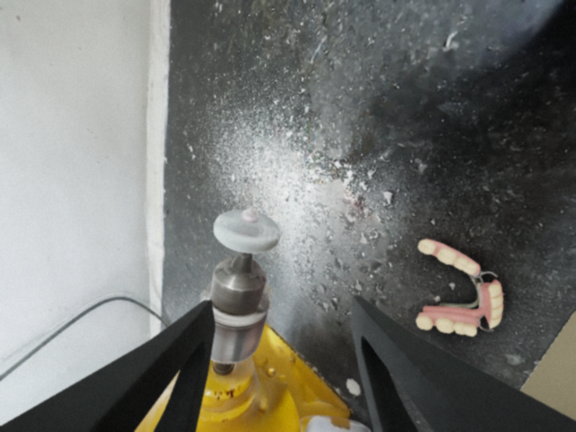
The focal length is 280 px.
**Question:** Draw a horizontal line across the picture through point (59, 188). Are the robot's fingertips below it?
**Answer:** Yes

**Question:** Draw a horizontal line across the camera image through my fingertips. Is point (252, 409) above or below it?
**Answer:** Below

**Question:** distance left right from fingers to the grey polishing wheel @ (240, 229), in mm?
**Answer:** left 19

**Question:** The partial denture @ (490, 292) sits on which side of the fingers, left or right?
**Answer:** right

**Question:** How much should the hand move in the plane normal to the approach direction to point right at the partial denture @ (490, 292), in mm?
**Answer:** right 113; down 21

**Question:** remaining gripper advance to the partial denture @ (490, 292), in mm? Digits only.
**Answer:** 35

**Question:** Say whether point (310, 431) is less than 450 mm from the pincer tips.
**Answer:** Yes

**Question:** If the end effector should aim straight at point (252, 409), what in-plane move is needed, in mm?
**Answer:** left 21; down 115

